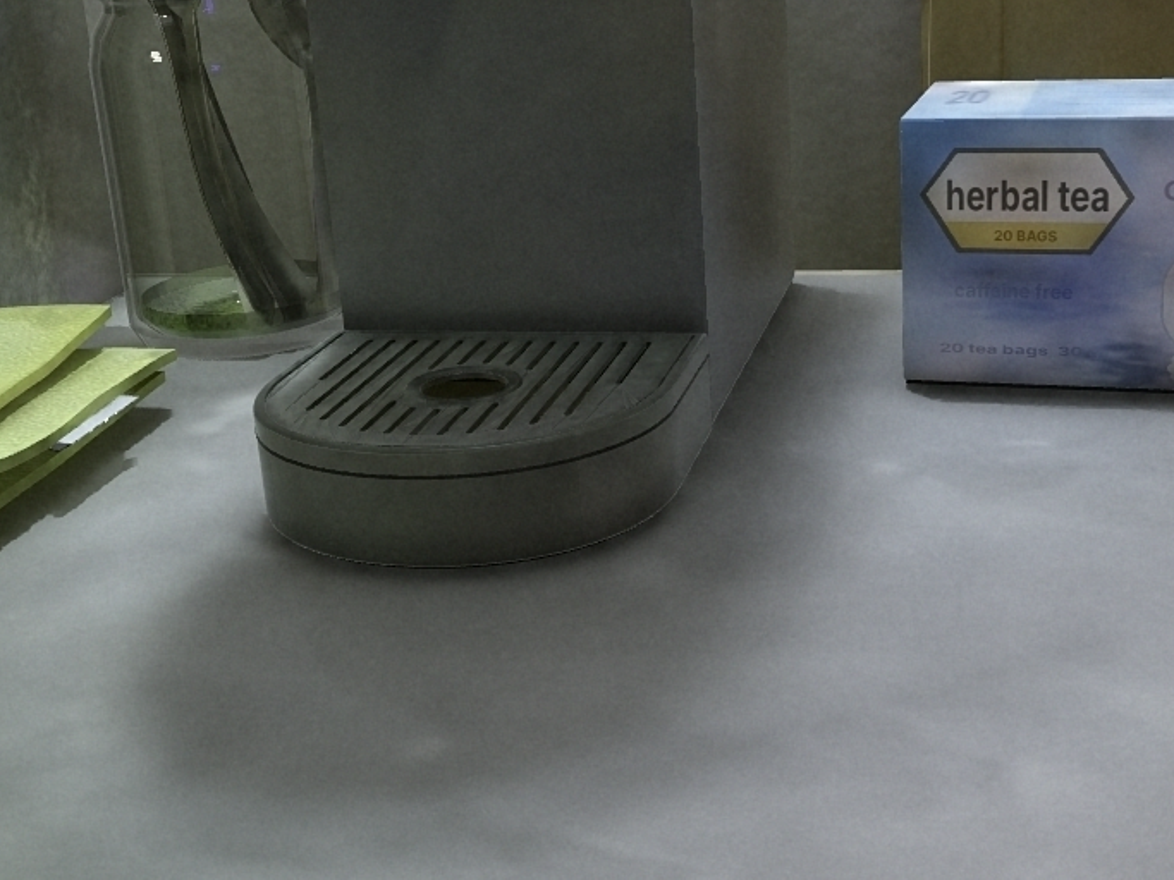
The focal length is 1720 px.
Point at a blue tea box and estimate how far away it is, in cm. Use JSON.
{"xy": [1049, 198], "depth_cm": 48.2}
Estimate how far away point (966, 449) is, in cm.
46.0
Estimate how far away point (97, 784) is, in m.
0.32
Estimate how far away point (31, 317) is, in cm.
52.6
